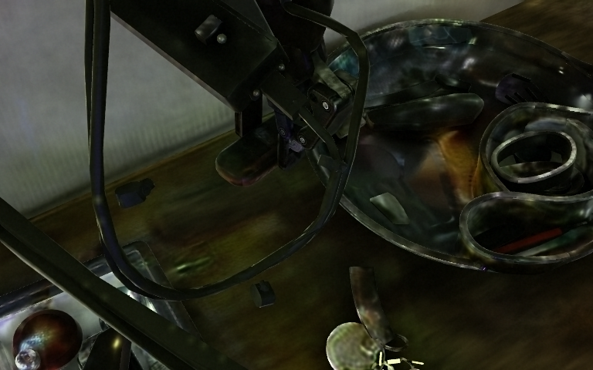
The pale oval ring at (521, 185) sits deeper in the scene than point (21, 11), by 99 mm.
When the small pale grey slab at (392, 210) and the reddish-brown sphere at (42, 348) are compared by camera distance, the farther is the small pale grey slab.
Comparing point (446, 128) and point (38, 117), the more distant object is point (446, 128).
